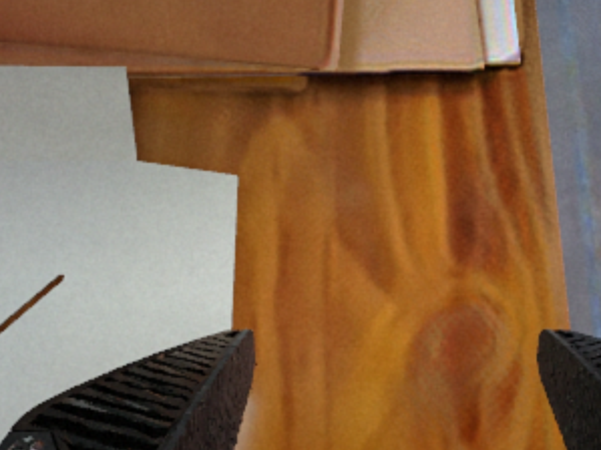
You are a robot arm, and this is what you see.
- The spot at (31, 223) is how far from the camera? Use mm. Digits only.
= 223
- Work out how far the spot at (153, 199) is from the camera's viewpoint. Use mm. Digits only.
= 223
- Compute the depth of the spot at (23, 171) in camera coordinates. Use mm. Digits only.
= 229
- Let me know the depth of the spot at (83, 392). Use mm. Digits only.
= 111
